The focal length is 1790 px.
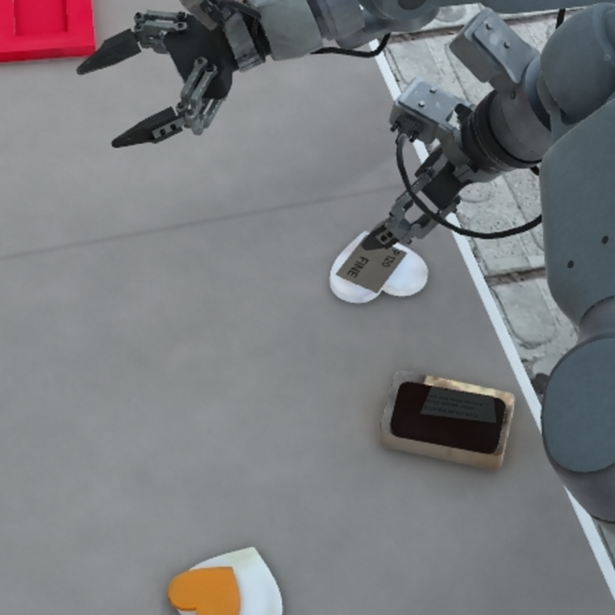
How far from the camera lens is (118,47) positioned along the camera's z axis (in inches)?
62.19

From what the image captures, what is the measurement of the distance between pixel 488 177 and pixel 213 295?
0.998 ft

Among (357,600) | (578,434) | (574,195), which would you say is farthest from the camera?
(357,600)

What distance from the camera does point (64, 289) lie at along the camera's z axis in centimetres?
163.1

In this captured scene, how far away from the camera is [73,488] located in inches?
58.48

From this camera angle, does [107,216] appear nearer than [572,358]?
No

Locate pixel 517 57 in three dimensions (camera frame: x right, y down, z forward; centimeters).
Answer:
(16.2, -19.3, 138.0)

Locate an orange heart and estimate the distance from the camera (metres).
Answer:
(210, 607), 1.396 metres

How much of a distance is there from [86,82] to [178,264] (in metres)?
0.27

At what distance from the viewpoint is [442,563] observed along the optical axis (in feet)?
4.73

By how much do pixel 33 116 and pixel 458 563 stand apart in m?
0.65

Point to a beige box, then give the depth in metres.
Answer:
(395, 444), 1.510 metres

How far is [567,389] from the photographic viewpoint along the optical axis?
1.10 metres

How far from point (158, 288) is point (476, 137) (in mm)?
361

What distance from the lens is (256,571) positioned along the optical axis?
1424 millimetres

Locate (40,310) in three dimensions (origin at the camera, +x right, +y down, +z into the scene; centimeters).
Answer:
(-24.1, 0.3, 161.4)

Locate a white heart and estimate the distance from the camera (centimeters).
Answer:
(401, 281), 163.1 centimeters

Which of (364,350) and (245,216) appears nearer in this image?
(364,350)

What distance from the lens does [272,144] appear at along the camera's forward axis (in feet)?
5.78

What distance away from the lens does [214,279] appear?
1.64 meters
